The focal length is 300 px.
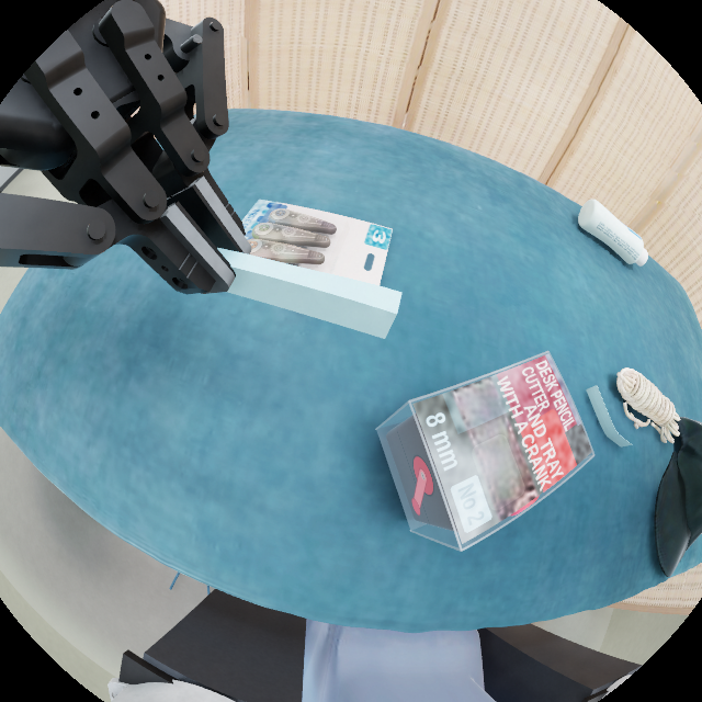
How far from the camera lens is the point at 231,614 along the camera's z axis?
0.804 feet

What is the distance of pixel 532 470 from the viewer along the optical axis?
136 mm

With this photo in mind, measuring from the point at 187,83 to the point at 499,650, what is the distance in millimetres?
744

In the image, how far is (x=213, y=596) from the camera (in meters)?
0.272

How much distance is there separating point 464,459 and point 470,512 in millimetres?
28

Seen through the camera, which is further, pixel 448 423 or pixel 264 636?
pixel 264 636

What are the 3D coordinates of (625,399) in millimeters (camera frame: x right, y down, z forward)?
(337, 60, 248)

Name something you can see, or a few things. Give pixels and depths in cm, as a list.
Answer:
- white bottle [592, 213]: 36.2 cm
- clear plastic box [523, 434]: 14.4 cm

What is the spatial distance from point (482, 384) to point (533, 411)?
40 millimetres

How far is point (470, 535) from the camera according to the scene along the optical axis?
0.389 feet

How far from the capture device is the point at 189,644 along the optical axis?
15.0 centimetres

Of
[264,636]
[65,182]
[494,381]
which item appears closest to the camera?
[65,182]

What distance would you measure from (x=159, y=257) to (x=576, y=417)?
234 millimetres

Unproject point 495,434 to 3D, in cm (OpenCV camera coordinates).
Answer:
(7.8, 4.6, 14.3)

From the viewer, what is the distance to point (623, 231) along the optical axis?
352 mm

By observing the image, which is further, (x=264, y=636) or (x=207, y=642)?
(x=264, y=636)

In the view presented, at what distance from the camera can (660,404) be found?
0.224m

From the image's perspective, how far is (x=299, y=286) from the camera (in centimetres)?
9.6
